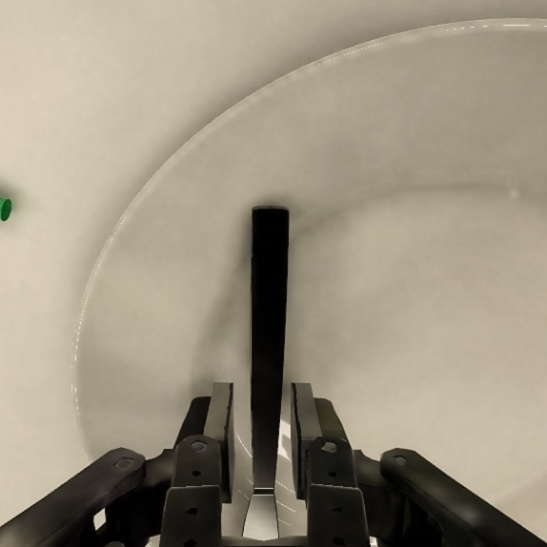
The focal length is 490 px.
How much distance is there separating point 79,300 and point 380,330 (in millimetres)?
114

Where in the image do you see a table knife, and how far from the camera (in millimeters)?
(271, 228), 145 millimeters

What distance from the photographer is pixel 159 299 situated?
0.520 ft

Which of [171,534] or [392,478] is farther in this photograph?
[392,478]

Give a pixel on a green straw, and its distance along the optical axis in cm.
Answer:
(0,208), 16.1 cm

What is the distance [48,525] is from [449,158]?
138 mm

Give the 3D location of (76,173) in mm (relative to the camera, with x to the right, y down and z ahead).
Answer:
(-67, -34, 164)

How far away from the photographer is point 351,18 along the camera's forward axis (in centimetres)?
14.4

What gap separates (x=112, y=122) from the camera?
0.156 metres

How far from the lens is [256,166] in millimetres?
138

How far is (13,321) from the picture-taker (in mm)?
190

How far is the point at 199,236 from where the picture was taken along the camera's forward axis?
149 millimetres

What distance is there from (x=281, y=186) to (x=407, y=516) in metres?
0.094

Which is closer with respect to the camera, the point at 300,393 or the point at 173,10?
the point at 173,10

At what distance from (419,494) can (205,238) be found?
9.0cm

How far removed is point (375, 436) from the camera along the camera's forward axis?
0.201m

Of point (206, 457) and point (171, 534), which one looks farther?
point (206, 457)

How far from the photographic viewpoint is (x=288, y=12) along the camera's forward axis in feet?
0.470

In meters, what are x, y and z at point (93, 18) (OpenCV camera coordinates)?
(-0.053, -0.075, 0.143)
